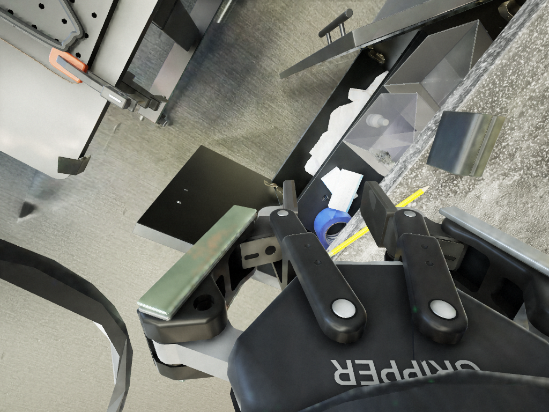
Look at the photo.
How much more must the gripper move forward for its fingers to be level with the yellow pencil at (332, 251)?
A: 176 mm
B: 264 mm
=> A: 176 mm
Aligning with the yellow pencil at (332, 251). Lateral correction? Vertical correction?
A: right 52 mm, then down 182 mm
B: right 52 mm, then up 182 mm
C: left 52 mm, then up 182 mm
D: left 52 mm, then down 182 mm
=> A: right 52 mm, then down 182 mm
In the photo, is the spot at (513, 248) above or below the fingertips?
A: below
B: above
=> A: below
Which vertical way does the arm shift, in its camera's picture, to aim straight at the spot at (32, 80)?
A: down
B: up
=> B: up
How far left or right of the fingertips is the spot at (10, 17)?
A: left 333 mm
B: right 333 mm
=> A: left 333 mm
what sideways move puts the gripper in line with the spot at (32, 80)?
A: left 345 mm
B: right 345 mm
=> A: left 345 mm
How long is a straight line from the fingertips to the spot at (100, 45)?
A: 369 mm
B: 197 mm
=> A: 369 mm
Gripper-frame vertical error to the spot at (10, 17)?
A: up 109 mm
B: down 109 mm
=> A: up 109 mm
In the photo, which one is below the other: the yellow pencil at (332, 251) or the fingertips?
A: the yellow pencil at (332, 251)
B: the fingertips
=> A: the yellow pencil at (332, 251)
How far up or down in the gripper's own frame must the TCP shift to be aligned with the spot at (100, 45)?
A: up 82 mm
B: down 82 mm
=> A: up 82 mm
